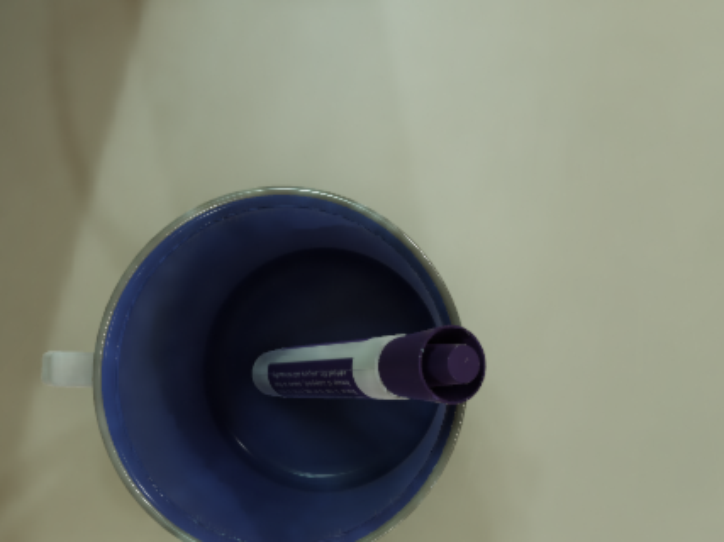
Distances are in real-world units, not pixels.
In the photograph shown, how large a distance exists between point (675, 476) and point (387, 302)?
0.12m

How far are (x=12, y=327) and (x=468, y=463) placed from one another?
173mm

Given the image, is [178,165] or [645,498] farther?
[178,165]

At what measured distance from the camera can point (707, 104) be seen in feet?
1.01

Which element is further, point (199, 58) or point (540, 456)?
point (199, 58)

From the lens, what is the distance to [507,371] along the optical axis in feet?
1.01

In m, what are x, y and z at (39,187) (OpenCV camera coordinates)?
(-0.120, -0.031, 0.331)

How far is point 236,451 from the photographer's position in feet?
1.01

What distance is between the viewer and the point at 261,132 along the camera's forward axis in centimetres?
32.5

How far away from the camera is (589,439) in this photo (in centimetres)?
30.3

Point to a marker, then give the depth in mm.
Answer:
(295, 375), 268 mm

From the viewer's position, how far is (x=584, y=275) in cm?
30.8

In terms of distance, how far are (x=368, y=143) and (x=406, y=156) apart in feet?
0.05

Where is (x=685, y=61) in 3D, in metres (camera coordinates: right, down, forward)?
(0.115, -0.074, 0.311)

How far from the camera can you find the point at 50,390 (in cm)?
32.3

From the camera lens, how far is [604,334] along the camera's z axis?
0.31 meters

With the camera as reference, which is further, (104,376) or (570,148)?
(570,148)

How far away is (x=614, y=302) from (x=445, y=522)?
9.6cm
